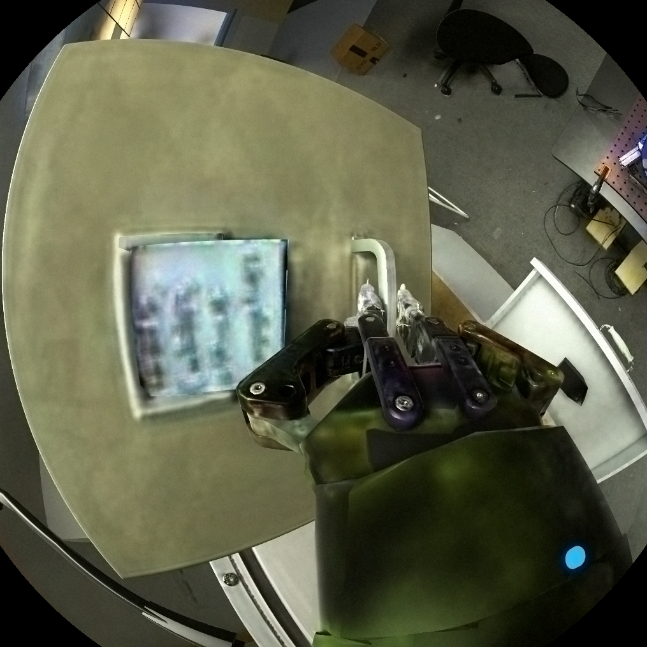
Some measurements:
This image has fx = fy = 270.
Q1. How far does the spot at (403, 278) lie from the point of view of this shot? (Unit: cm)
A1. 20.6

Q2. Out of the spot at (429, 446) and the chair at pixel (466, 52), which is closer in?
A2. spot at (429, 446)

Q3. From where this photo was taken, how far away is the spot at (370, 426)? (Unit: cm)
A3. 7.3

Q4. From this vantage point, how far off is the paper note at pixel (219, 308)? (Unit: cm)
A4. 12.3

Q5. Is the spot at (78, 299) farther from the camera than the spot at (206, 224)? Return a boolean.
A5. false

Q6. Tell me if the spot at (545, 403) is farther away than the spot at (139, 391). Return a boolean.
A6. false

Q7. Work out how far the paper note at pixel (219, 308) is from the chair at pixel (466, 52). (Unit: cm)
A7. 161.7

